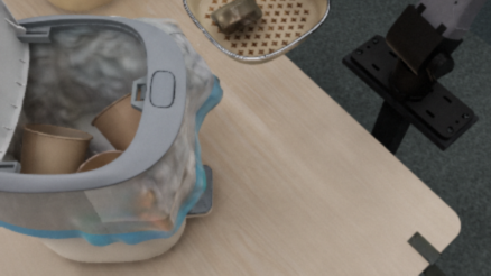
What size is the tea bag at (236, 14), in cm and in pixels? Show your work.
Real size ~ 5.0 cm
Edge pixels: (216, 25), (257, 4)
Size in pixels = sqrt((257 - 216)**2 + (25 - 4)**2) = 46 px
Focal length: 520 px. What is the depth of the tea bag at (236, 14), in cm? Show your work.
Distance = focal length * real size / size in pixels = 520 * 5.0 / 46 = 56.5 cm
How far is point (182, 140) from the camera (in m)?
0.48
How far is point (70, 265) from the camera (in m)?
0.63
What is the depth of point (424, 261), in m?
0.66
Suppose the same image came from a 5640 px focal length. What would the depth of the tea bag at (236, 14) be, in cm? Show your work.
Distance = focal length * real size / size in pixels = 5640 * 5.0 / 46 = 613.0 cm
